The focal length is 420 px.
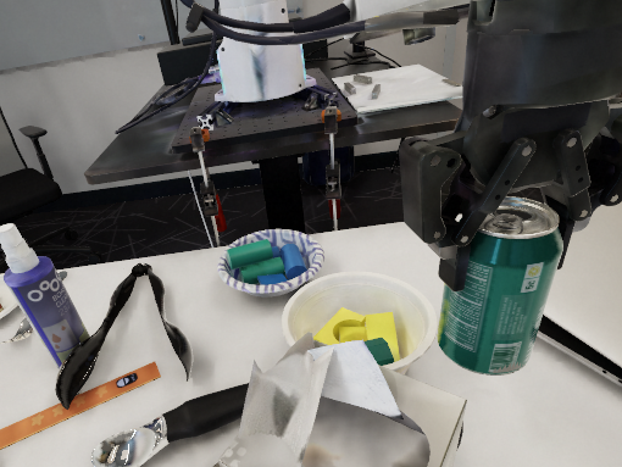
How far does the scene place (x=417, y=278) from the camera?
0.580 meters

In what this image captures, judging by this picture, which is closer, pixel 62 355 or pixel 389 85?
pixel 62 355

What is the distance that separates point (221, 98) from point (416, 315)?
0.536m

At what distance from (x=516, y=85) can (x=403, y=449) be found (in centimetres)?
23.0

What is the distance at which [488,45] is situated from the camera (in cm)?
22.4

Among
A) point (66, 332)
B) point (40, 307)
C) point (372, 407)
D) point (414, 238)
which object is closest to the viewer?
point (372, 407)

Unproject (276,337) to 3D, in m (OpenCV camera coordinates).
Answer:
(-0.044, 0.127, 0.499)

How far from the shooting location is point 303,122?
2.279ft

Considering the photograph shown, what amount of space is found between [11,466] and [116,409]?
107 mm

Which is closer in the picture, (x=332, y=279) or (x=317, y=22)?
(x=317, y=22)

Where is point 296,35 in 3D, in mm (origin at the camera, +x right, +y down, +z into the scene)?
(-10, -109, 242)

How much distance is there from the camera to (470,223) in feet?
0.864

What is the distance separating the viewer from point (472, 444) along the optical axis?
372 millimetres

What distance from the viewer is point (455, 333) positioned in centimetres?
31.5

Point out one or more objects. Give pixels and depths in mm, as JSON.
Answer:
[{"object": "green soda can", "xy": [518, 260], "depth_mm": 268}]

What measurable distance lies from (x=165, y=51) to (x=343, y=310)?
3.366ft

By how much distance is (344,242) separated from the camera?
2.212 feet

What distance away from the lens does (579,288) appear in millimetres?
484
